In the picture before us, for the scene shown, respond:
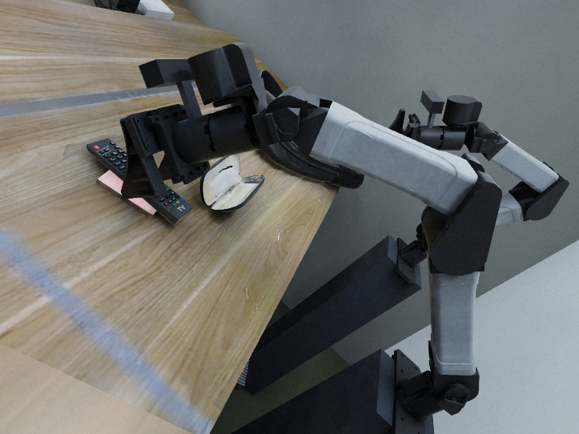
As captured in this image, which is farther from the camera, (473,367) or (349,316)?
(349,316)

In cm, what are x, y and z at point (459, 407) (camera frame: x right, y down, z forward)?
(26.7, 29.9, 53.9)

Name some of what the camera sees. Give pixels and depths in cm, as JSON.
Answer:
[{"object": "black tv remote", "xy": [109, 158], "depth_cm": 48.7}, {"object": "glasses case", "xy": [235, 194], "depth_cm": 66.8}]

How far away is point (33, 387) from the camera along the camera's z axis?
0.296 m

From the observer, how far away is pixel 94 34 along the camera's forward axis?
28.50 inches

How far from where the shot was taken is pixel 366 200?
153.8 cm

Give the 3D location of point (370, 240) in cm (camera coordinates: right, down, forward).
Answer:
(38.0, 11.2, 160.6)

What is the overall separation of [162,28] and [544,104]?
50.95 inches

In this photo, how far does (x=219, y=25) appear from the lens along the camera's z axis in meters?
1.438

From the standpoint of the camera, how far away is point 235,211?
2.116 feet

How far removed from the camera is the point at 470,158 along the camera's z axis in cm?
41.6

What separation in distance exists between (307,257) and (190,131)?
137.3cm

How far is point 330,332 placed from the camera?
116.3cm

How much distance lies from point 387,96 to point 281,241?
3.085 ft

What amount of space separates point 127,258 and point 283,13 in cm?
126.4

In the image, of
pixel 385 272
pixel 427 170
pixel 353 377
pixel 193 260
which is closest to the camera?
pixel 427 170

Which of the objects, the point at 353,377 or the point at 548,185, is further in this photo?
the point at 548,185

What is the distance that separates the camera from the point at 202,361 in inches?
16.21
